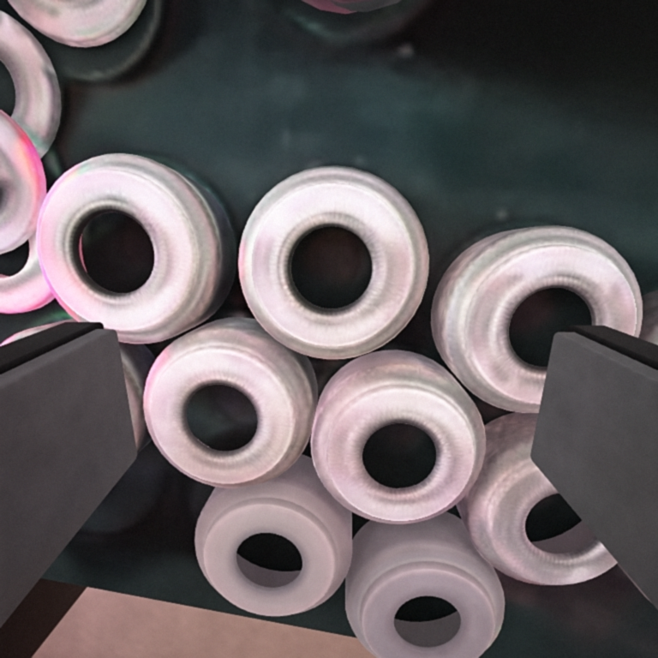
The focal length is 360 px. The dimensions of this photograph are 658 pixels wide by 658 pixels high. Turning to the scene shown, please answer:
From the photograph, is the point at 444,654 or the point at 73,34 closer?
the point at 73,34

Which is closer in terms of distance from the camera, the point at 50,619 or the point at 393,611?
the point at 393,611

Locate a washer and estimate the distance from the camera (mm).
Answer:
[24, 47], 134 mm

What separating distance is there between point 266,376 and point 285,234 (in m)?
0.050

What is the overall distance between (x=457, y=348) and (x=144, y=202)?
11.9cm

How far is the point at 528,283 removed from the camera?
0.120 metres

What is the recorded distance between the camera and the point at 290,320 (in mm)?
127

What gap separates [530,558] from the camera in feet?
0.462

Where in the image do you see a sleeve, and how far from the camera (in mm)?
(562, 260), 118 mm

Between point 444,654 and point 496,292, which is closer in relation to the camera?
point 496,292

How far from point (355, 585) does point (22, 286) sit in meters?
0.189

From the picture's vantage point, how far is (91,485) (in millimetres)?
58

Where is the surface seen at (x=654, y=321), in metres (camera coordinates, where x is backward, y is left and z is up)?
(-0.129, -0.115, 0.003)

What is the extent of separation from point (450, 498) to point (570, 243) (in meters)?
0.100

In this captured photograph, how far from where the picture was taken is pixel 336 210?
118mm

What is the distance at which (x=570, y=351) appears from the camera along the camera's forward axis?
0.061 metres

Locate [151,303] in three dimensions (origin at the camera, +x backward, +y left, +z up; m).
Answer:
(-0.128, 0.063, 0.009)

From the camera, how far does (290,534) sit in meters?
0.145

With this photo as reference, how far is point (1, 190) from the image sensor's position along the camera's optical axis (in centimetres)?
13.9
